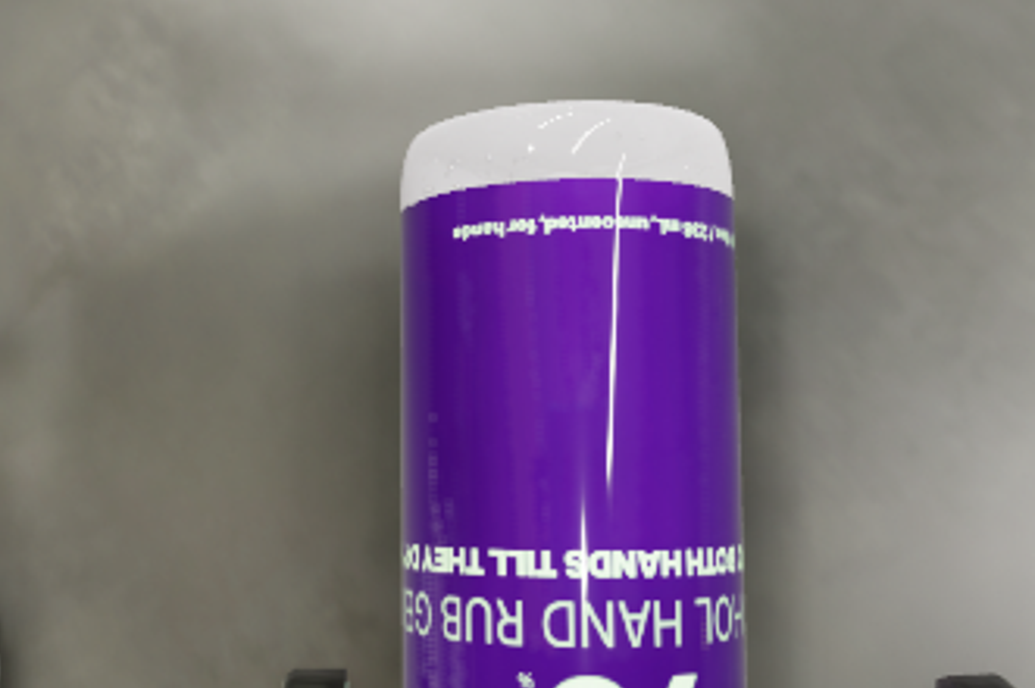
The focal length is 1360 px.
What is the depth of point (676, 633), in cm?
17.3
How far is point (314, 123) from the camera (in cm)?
24.0
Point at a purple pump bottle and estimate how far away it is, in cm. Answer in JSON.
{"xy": [545, 498], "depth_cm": 17.3}
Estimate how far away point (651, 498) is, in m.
0.173
